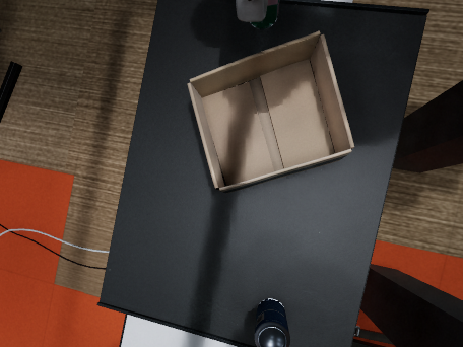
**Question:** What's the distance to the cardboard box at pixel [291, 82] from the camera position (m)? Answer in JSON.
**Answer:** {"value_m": 0.59}

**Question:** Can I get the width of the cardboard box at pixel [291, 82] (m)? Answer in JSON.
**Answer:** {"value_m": 0.22}

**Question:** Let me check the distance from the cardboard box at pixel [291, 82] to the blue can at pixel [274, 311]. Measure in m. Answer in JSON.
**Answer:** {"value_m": 0.40}

